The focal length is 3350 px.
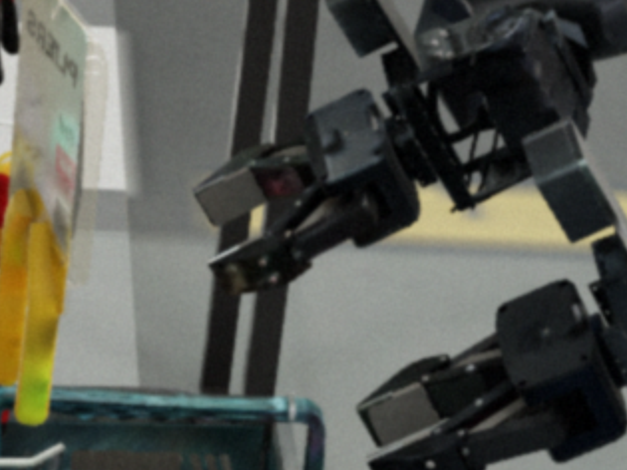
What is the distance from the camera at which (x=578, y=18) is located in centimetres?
201.8

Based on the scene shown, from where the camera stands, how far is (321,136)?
2002mm

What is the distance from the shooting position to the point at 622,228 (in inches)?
66.71

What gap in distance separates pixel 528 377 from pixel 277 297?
1510mm

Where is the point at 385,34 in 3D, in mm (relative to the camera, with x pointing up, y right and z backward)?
(115, 41, -1934)

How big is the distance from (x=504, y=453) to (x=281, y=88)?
1.399 meters

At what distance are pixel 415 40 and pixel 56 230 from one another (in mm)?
485

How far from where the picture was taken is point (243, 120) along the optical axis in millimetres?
3493

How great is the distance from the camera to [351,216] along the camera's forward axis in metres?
1.964

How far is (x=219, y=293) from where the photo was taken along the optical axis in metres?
3.599

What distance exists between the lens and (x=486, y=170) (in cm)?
201.2

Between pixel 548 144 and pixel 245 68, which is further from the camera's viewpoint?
pixel 245 68

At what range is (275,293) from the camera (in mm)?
3226

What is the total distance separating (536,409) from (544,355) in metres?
0.030

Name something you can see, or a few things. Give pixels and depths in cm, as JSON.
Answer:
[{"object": "blue grey basket", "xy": [128, 413], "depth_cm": 194.1}]

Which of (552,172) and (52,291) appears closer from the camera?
(52,291)

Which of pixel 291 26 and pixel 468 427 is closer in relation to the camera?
pixel 468 427

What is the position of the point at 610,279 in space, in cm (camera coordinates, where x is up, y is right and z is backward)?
(-2.3, 15.2, -172.0)
